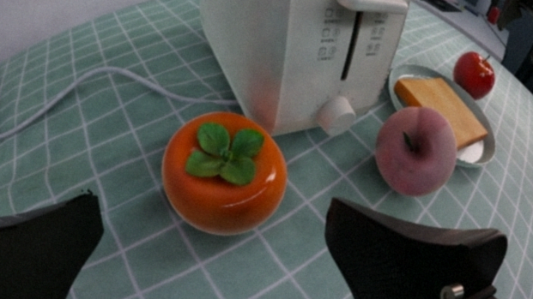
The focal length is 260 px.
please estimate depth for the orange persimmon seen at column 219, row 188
approximately 142 mm

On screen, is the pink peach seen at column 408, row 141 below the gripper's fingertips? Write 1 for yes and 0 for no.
0

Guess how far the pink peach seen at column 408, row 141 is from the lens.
approximately 165 mm

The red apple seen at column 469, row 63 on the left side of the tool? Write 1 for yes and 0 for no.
0

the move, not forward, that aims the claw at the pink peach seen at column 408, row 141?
right: 142 mm; up: 19 mm

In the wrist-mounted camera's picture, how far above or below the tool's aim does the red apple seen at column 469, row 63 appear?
up: 115 mm

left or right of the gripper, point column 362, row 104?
right

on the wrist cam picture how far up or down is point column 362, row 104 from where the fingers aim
up: 42 mm

